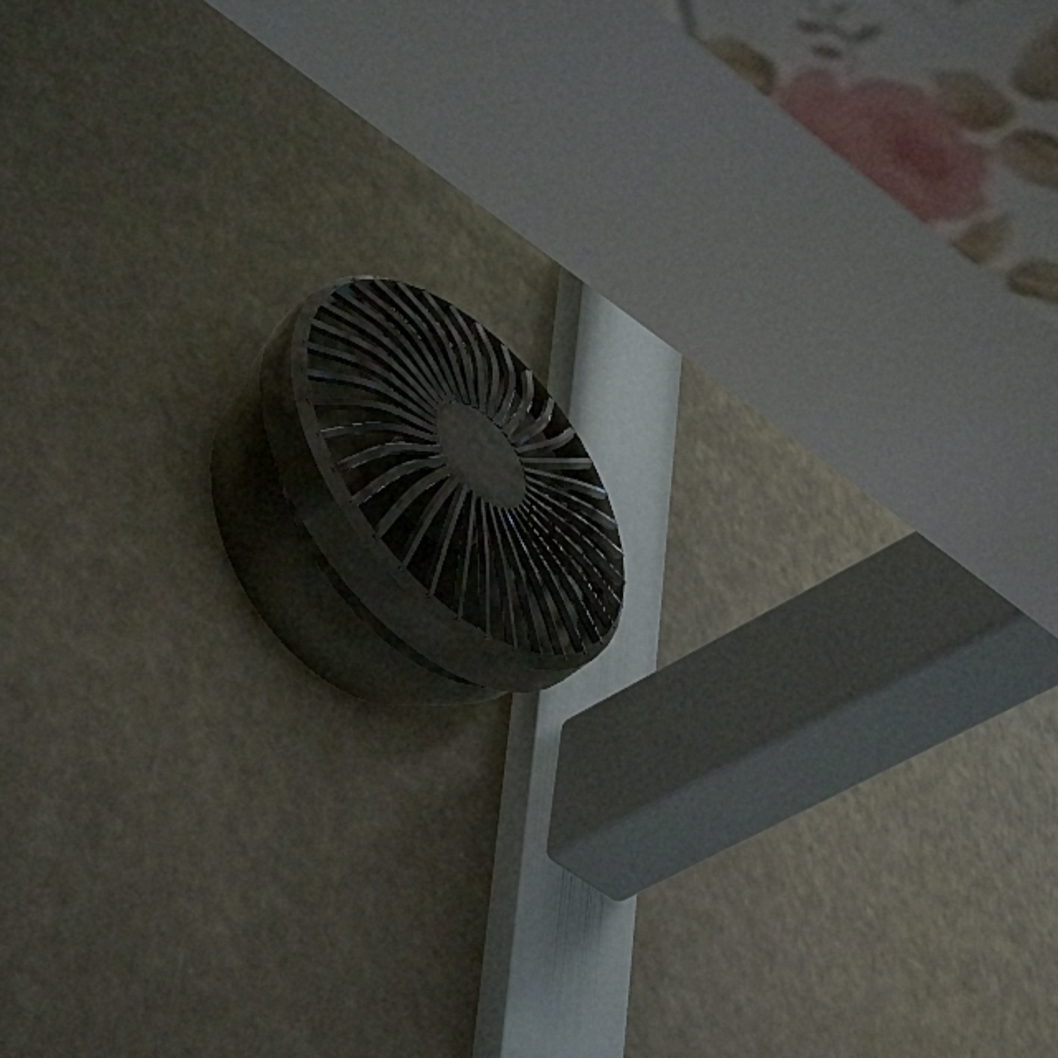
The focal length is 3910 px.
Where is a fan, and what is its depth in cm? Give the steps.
Position in the image: (422, 435)
Edge pixels: (281, 319), (530, 692)
Size in the image = √((530 - 281)² + (692 - 319)²) = 448 px
Physical size ≈ 19.8 cm
Distance from the camera = focal length · physical size / size in the image = 3910 · 19.8 / 448 = 172.8 cm
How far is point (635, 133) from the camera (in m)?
0.973
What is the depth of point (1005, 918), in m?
2.059
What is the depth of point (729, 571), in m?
2.013
